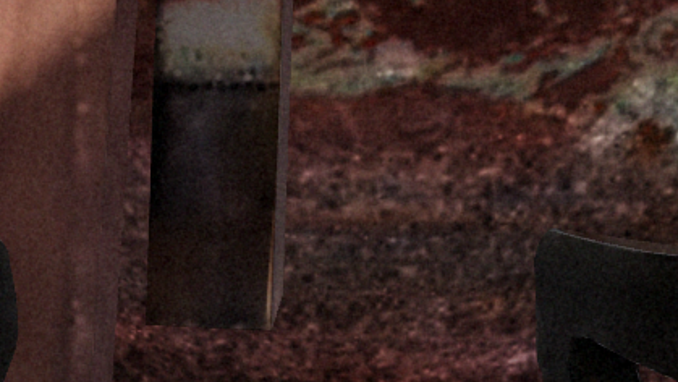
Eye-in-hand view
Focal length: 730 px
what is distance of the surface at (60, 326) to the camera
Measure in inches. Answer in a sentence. It's 5.4 inches away.
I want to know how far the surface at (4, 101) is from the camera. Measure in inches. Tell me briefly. Estimated at 5.3 inches.
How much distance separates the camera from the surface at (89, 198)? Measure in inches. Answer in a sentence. Its depth is about 5.3 inches.
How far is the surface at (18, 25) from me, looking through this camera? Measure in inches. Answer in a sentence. I'd estimate 5.3 inches.
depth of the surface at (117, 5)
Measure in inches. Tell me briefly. Close to 5.3 inches.
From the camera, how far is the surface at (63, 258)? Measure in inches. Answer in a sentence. It's roughly 5.4 inches from the lens.
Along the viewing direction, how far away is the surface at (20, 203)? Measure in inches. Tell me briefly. 5.3 inches.
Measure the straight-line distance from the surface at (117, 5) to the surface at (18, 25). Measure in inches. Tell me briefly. Straight line: 0.7 inches.
